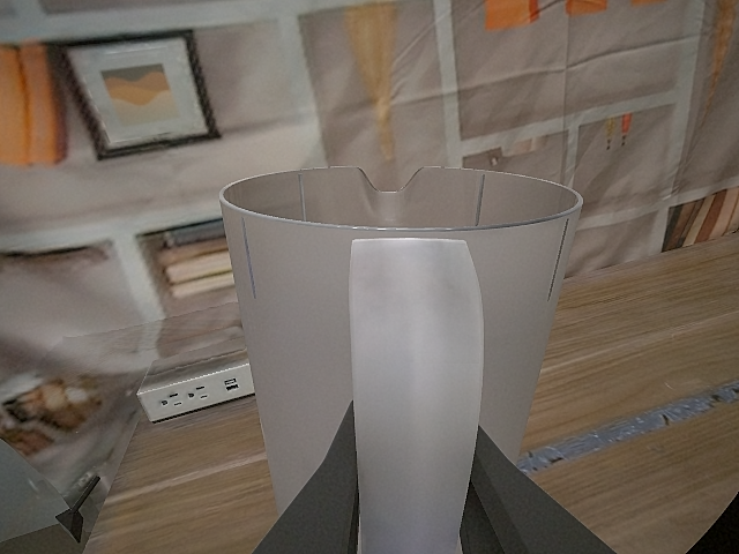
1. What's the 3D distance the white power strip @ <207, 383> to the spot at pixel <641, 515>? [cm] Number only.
42.6
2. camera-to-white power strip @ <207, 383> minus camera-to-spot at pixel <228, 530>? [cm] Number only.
13.2
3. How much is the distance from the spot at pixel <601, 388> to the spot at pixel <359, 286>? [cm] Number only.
40.6
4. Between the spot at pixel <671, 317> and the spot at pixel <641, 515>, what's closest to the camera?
spot at pixel <641, 515>
